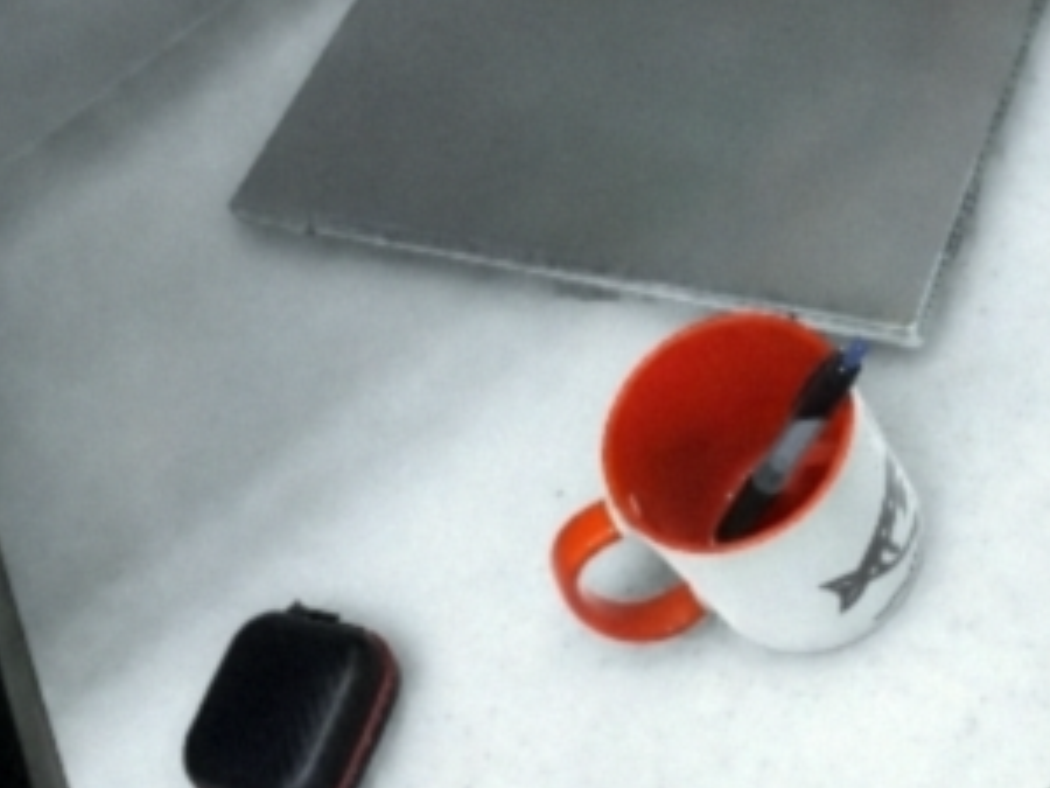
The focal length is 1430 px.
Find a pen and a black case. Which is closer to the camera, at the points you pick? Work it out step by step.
Pen: pixel (841, 379), depth ≈ 41.7 cm
Black case: pixel (264, 737), depth ≈ 51.6 cm
Depths: 41.7 < 51.6
Closer: pen
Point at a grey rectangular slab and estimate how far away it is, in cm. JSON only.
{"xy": [785, 8], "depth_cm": 63.2}
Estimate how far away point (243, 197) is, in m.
0.688
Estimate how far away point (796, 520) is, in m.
0.417
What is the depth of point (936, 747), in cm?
46.7
